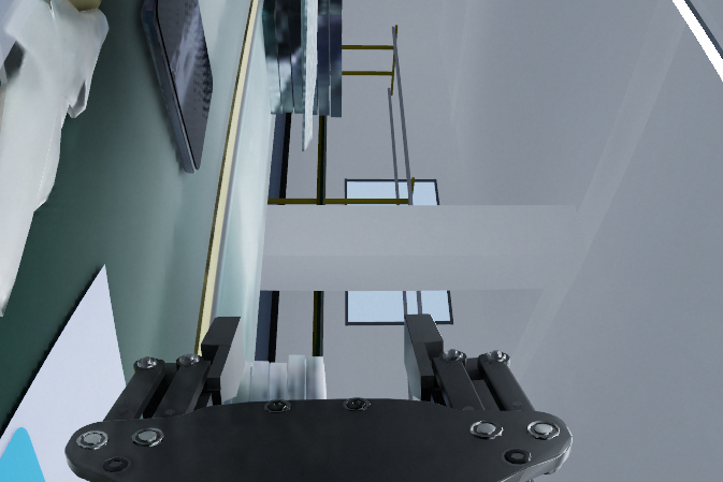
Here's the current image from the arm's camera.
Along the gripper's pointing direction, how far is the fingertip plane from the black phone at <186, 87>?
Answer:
around 0.388 m
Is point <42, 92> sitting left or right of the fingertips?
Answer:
left
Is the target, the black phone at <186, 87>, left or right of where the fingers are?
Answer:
left
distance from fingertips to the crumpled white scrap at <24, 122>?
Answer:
around 0.163 m
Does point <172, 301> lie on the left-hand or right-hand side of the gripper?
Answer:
left
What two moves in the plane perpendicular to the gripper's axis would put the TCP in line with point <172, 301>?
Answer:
left 0.137 m, down 0.126 m
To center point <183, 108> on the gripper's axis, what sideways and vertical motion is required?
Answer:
left 0.122 m, up 0.039 m
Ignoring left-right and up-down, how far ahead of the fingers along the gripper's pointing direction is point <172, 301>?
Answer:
around 0.364 m
